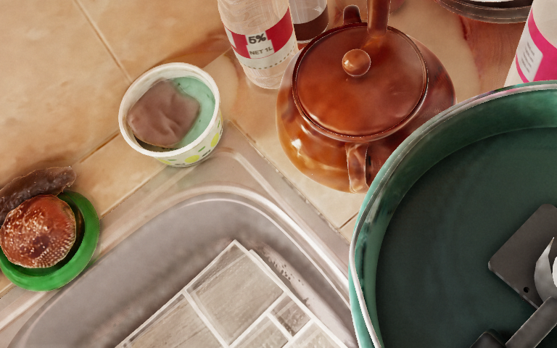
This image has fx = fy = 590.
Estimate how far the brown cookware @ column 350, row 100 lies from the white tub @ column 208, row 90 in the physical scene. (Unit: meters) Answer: approx 0.219 m
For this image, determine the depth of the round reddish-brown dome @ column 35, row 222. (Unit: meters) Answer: It's about 0.692 m away.
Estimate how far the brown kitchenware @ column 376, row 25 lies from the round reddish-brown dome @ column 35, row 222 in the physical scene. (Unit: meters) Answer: 0.450 m or so.
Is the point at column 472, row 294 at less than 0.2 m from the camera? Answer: no
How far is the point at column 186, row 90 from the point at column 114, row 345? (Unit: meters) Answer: My estimate is 0.367 m.
